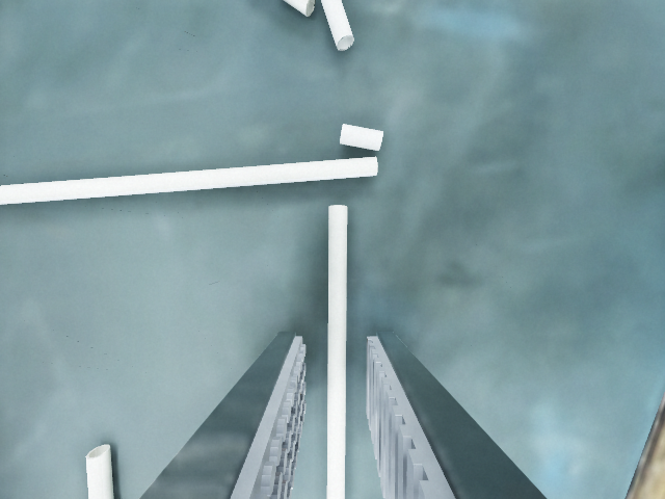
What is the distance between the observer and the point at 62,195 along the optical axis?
0.07 meters

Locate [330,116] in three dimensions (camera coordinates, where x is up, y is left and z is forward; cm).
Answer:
(4.0, 0.0, 7.4)

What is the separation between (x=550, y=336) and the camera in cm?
7.7

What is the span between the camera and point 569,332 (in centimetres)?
7.7

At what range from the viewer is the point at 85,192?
70mm

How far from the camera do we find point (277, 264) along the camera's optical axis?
7.6 centimetres

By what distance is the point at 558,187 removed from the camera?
0.246 ft

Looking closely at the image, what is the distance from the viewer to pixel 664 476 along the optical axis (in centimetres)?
8.0

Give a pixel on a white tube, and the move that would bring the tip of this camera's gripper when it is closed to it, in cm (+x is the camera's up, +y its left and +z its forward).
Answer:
[99, 469], offset (-3.0, 7.0, 0.6)

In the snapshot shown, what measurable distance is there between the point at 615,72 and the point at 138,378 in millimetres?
172

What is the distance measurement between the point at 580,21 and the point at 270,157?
10.0 centimetres

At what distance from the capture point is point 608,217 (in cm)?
7.5

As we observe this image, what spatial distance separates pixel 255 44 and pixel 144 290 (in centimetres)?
8.1

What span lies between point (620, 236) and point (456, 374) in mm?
66

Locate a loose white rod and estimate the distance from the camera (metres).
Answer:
(339, 375), 0.071 metres

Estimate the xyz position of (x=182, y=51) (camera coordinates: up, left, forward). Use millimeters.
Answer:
(59, 44, 73)
